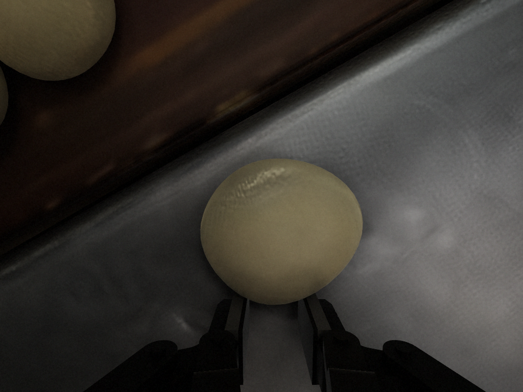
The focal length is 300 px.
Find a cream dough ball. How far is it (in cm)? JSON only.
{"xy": [254, 239], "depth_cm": 10.4}
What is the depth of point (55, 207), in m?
0.149
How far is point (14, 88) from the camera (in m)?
0.142
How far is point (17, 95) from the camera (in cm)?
14.3
